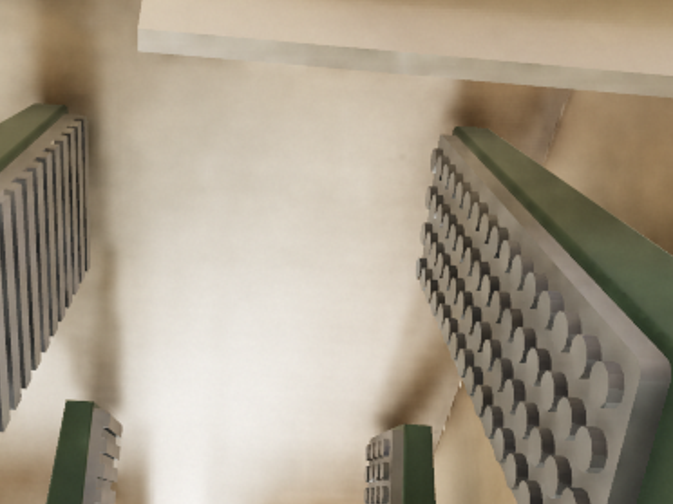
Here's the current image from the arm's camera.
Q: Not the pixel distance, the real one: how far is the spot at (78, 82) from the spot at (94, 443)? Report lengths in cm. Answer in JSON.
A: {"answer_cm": 6.2}
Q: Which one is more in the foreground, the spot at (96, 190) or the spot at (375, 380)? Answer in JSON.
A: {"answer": "spot at (96, 190)"}
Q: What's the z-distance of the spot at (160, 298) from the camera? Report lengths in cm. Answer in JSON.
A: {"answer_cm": 14.1}
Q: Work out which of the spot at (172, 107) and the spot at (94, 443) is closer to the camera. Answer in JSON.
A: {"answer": "spot at (172, 107)"}
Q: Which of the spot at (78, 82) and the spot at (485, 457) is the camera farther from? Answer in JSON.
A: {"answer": "spot at (485, 457)"}
